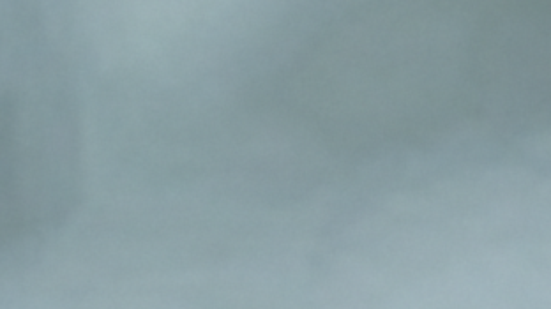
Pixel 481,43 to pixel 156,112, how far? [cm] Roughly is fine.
2 cm
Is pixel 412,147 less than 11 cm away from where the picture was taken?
Yes
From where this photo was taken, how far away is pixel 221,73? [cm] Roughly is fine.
7 cm
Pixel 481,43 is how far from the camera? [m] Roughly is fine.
0.07 m
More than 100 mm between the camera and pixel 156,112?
No
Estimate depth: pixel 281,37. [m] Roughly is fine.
0.07 m
